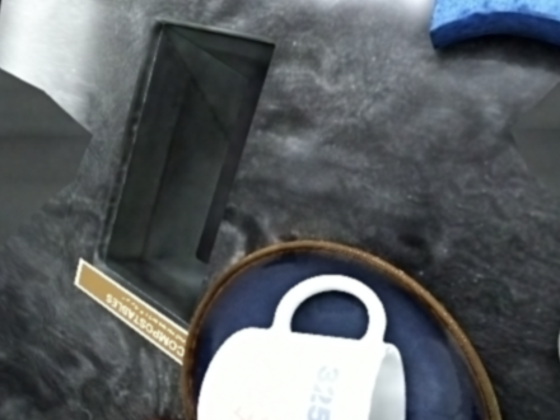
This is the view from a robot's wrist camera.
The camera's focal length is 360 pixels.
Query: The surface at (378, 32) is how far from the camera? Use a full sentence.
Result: Relative to the camera, the surface at (378, 32) sits at a depth of 24.6 cm.
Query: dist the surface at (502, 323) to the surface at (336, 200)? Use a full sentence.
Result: The estimated distance from the surface at (336, 200) to the surface at (502, 323) is 12.8 cm.
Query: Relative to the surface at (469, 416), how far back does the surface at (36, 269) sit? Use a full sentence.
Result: The distance from the camera to the surface at (36, 269) exceeds that to the surface at (469, 416) by 27.1 cm.
